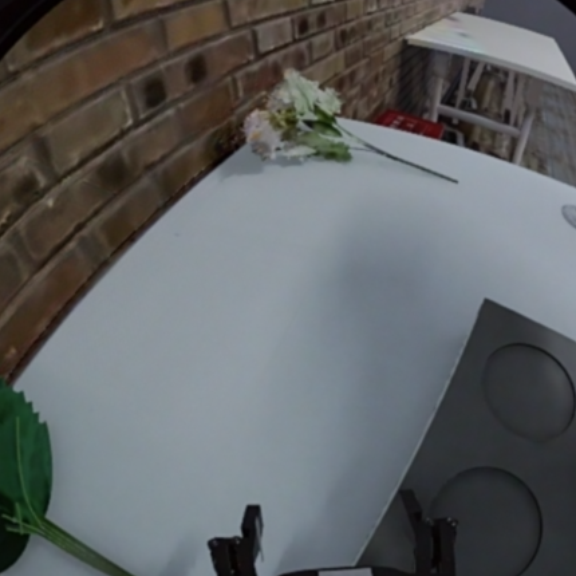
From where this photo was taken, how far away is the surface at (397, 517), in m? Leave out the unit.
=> 0.19
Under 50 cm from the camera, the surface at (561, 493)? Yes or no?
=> yes
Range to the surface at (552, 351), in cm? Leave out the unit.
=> 26
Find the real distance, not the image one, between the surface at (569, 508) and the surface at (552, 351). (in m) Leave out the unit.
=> 0.13
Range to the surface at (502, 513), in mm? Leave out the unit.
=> 186
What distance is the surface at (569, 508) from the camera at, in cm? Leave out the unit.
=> 18
